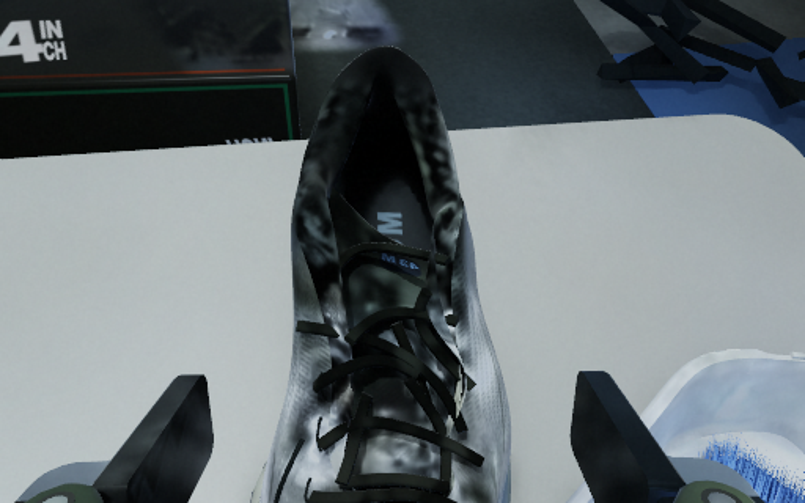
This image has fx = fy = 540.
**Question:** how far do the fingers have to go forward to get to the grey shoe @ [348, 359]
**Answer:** 3.9 cm

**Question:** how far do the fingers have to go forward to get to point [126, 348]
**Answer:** 11.9 cm

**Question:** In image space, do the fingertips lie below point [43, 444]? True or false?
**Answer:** false

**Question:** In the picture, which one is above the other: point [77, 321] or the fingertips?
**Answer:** point [77, 321]

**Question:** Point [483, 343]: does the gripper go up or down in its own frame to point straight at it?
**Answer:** down

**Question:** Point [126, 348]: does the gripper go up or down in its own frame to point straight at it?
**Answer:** down

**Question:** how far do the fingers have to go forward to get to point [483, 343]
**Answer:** 6.8 cm

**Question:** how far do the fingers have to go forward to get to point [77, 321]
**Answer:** 12.9 cm

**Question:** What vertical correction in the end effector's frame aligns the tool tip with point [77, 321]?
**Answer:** 4.5 cm down

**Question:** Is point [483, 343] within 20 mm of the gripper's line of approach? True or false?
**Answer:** false

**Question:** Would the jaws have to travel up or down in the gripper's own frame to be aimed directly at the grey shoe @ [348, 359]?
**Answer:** down

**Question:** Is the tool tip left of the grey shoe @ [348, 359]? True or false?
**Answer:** false

